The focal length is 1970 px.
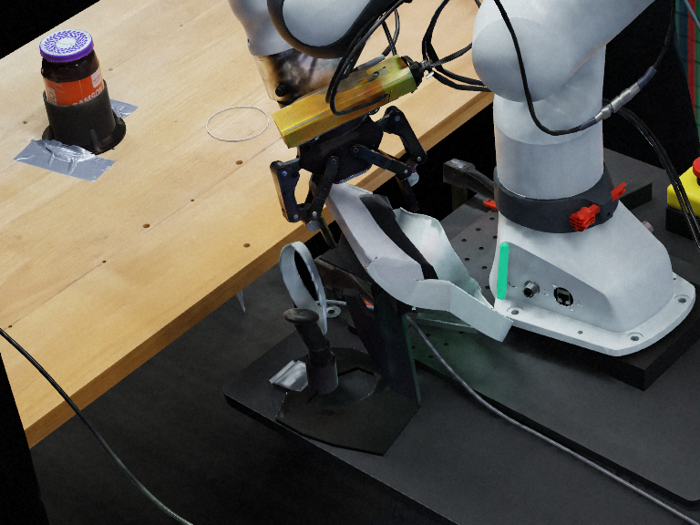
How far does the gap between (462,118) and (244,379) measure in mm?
546

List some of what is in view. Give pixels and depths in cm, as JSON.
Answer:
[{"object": "dark upright handle", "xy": [316, 324], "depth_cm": 203.8}, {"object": "dark cylindrical container", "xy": [68, 77], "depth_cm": 239.6}, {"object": "black taped holder", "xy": [96, 137], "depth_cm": 244.3}, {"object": "white curved headgear", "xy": [439, 280], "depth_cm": 196.2}]

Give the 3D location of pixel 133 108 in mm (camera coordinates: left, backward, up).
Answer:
(278, -2528, 198)

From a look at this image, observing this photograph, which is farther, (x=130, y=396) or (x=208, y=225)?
(x=130, y=396)

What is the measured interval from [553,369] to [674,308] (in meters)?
0.140

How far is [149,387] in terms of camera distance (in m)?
3.423

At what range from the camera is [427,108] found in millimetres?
2471

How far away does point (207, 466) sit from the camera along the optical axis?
10.662ft

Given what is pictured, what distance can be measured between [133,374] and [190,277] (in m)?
1.257

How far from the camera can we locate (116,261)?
7.431ft

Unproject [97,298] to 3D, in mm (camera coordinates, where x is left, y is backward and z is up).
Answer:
(284, -2211, -40)

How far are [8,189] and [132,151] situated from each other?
16.0 cm

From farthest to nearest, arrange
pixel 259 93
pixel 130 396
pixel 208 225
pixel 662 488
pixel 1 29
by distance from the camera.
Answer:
1. pixel 130 396
2. pixel 1 29
3. pixel 259 93
4. pixel 208 225
5. pixel 662 488

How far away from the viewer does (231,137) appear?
2.454 m

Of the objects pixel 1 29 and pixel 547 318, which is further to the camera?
pixel 1 29

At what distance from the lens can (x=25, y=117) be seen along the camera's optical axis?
2.532 metres

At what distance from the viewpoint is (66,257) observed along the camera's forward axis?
2.279 meters

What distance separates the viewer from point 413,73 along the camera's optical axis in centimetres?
183.5
